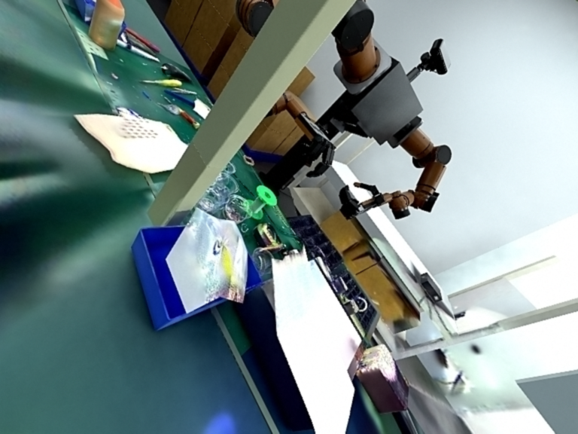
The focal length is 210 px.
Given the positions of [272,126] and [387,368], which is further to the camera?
[272,126]

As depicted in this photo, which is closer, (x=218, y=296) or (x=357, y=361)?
(x=218, y=296)

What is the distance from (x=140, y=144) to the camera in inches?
19.57

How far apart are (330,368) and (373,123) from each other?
115.8 centimetres

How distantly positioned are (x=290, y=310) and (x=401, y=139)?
124.8 centimetres

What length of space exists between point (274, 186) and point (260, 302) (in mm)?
1391

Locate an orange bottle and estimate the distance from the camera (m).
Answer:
(104,12), 0.591 m

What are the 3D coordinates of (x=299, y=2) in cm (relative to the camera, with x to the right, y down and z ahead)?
(1.1, -23.1, 23.0)

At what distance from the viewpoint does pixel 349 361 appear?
0.395m

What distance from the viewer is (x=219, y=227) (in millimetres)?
436

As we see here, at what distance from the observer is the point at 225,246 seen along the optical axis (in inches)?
16.37

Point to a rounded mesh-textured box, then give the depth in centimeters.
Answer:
(274, 242), 62.4 centimeters

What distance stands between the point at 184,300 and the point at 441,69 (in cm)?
139.0

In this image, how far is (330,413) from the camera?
304 mm

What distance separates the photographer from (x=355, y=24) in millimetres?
696

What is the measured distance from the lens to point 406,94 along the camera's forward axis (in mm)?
1057

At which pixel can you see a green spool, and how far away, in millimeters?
(270, 197), 661 millimeters

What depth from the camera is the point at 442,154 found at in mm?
1279

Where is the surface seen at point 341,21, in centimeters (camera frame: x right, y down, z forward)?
(17.0, -63.6, 69.5)

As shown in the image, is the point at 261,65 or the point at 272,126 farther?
the point at 272,126
